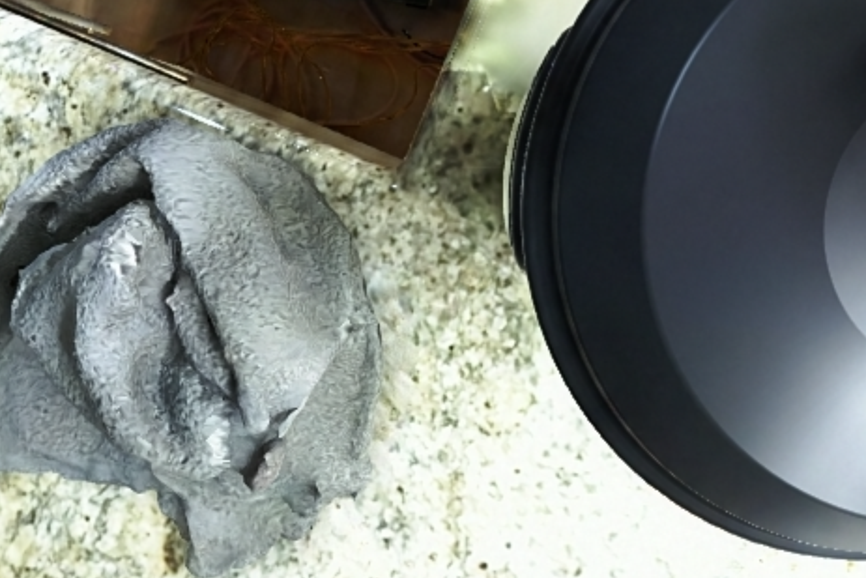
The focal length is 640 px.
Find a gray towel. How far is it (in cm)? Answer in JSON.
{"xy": [146, 300], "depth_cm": 37.0}
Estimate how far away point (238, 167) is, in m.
0.393
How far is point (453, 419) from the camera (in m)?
0.457
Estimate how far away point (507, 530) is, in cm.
46.4
